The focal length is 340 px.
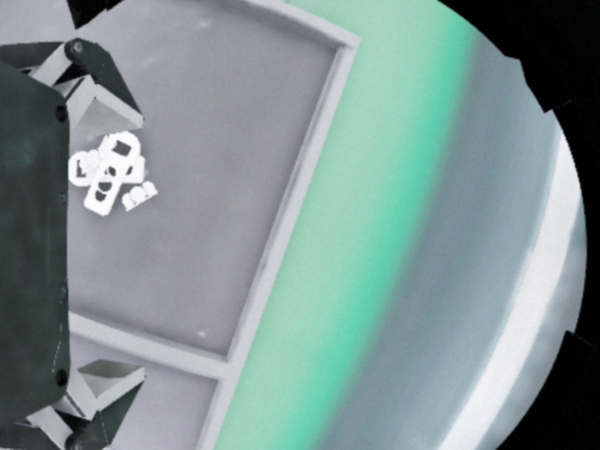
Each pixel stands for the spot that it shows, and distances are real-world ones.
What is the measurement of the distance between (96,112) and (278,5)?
173 mm

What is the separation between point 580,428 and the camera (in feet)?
0.03

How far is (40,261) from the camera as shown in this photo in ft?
0.20

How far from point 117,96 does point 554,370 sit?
14.6cm

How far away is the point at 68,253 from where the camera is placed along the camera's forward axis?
0.667 feet

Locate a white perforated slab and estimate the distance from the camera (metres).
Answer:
[124,165], 0.199 metres

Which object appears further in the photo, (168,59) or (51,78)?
(168,59)

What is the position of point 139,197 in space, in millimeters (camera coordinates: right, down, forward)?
(-110, -20, 213)

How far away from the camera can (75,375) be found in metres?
0.08

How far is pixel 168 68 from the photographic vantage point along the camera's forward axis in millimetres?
212

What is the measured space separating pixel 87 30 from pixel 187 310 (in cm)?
23.0

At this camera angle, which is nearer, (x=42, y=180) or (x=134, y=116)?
(x=42, y=180)

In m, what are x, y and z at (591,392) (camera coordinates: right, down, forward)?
(0.014, 0.008, 0.010)

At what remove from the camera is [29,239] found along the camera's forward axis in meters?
0.06

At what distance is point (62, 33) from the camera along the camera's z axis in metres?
0.18

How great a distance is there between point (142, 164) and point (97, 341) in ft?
0.43

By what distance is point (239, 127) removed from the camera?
229 mm

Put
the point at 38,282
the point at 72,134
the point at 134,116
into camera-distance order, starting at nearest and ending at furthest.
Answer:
1. the point at 38,282
2. the point at 134,116
3. the point at 72,134
